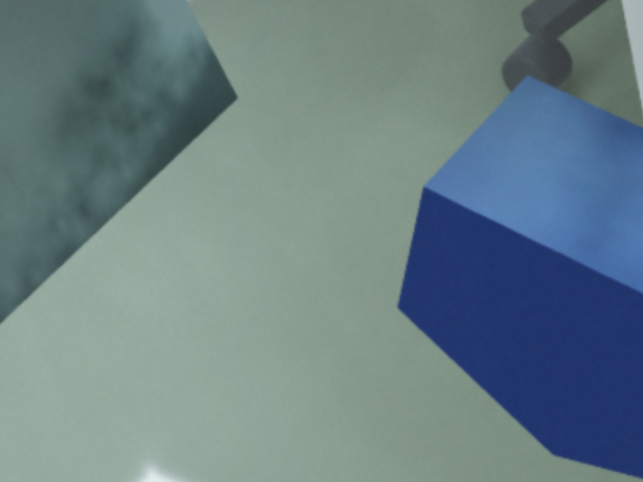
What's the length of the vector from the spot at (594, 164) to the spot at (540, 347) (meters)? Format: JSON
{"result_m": 0.059}
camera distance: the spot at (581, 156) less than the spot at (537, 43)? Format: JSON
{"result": true}
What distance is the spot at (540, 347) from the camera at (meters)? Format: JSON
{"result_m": 0.659}
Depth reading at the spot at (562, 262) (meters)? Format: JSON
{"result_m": 0.627}
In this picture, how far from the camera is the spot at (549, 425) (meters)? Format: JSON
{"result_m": 0.682}
